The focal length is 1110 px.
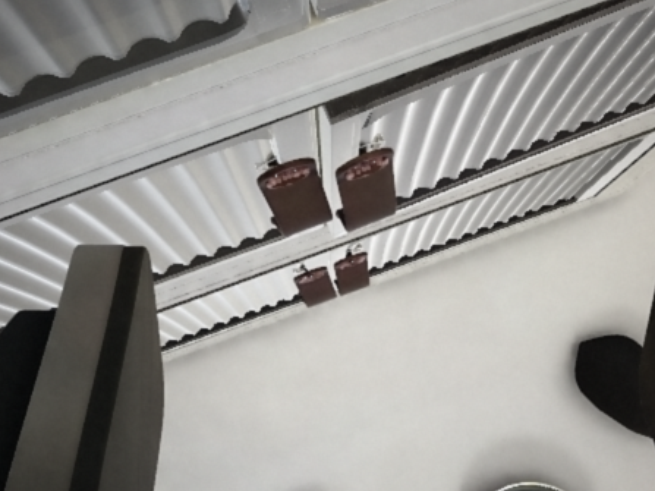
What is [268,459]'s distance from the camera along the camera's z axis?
799 millimetres

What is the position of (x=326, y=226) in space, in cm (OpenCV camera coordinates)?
(-0.1, -0.9, 50.4)

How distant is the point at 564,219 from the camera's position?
2.702ft

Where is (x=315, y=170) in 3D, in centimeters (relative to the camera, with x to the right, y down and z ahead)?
(-0.4, -2.5, 37.1)

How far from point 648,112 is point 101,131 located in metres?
0.334

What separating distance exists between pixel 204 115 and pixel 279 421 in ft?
1.816

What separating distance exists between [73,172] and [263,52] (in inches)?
2.56

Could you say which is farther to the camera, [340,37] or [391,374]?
[391,374]

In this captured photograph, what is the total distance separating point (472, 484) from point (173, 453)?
0.706 feet

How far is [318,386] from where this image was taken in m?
0.807

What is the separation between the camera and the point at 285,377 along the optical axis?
0.808 m

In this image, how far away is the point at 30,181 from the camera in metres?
0.274

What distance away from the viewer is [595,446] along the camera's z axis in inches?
31.45

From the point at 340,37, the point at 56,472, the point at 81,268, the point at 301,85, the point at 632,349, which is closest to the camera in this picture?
the point at 56,472

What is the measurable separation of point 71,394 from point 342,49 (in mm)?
187

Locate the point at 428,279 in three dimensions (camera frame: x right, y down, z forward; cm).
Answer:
(7.4, 2.5, 81.8)

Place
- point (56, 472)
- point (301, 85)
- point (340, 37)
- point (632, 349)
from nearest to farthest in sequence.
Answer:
point (56, 472)
point (340, 37)
point (301, 85)
point (632, 349)

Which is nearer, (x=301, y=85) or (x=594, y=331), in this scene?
(x=301, y=85)

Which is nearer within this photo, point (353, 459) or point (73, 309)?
point (73, 309)

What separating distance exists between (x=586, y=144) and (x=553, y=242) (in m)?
0.281

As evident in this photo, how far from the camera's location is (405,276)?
81.8 centimetres

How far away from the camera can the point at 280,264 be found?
561 millimetres

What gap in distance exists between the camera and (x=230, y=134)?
0.298m
